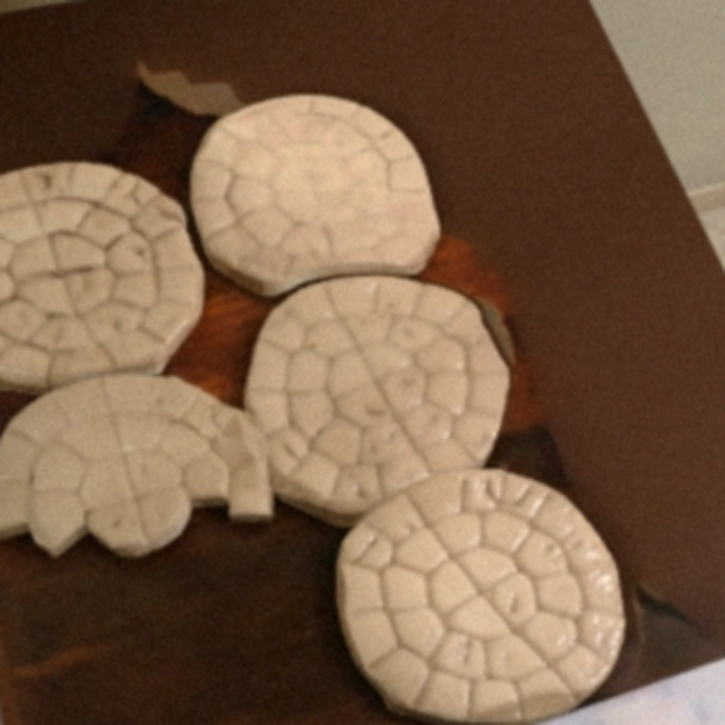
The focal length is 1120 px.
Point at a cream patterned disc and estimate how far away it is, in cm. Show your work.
Position in the image: (324, 400)
Endpoints: (265, 436), (487, 334)
Apparent size = sqrt((487 - 265)^2 + (436 - 334)^2) = 244 px
Physical size ≈ 25.4 cm
Distance from the camera = focal length * physical size / apparent size = 1120 * 25.4 / 244 = 116.6 cm
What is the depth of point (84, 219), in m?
1.187
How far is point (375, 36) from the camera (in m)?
1.355
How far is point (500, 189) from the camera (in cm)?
128.0
